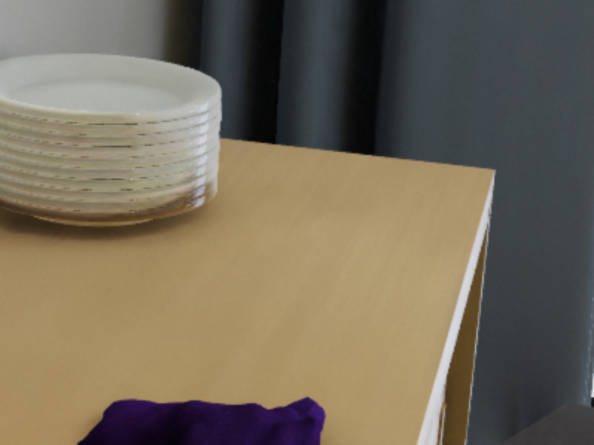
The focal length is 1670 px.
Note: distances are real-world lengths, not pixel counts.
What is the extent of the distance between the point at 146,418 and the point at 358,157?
0.647m

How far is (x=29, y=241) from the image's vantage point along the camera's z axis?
125.9 cm

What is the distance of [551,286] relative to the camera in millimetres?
1828

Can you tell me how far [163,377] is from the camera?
103.5 centimetres

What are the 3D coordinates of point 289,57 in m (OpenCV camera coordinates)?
(-0.008, -0.180, 1.816)

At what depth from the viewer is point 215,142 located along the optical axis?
1.324 metres

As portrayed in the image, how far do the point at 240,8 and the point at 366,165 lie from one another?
39.5 cm

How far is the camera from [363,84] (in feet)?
6.340

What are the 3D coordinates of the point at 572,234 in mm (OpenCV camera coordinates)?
(297, 13, 1808)

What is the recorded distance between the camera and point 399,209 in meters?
1.399

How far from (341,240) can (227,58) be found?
0.578 metres

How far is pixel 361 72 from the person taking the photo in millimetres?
1916

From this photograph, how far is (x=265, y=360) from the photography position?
107.1 cm

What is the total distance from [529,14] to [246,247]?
0.591 metres
